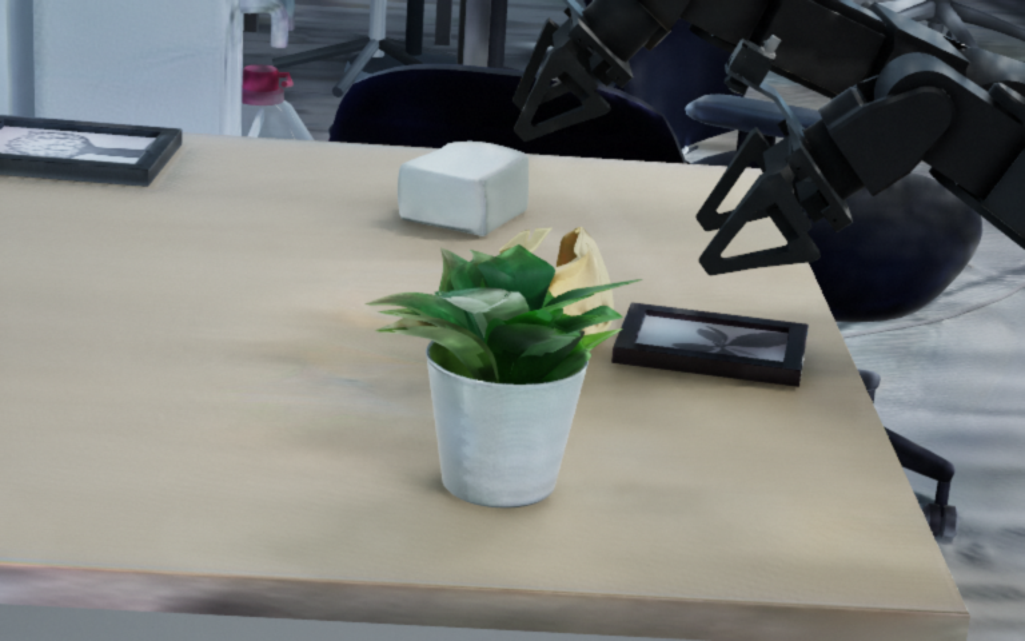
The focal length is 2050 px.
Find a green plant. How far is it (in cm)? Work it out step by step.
Pixel: (518, 375)
Edges: (393, 323), (577, 400)
Span in pixels = sqrt((577 - 393)**2 + (400 - 323)**2) = 199 px
True span ~ 13.5 cm
Distance = focal length * true span / span in pixels = 2050 * 13.5 / 199 = 139.1 cm
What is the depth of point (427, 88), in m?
2.449
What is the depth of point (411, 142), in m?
2.504
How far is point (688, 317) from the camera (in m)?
1.749
